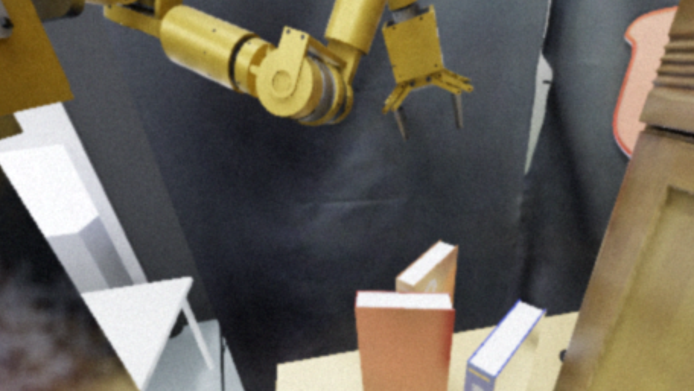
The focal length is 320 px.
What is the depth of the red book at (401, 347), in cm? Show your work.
Actual size ≈ 15.8 cm
Opposite edges: (359, 347), (451, 349)
Size in the image = sqrt((451 - 359)^2 + (349 - 347)^2) = 92 px
Distance = focal length * actual size / size in the image = 320 * 15.8 / 92 = 55.0 cm
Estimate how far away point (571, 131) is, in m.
0.821
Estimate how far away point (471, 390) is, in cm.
43.9
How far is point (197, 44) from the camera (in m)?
0.438
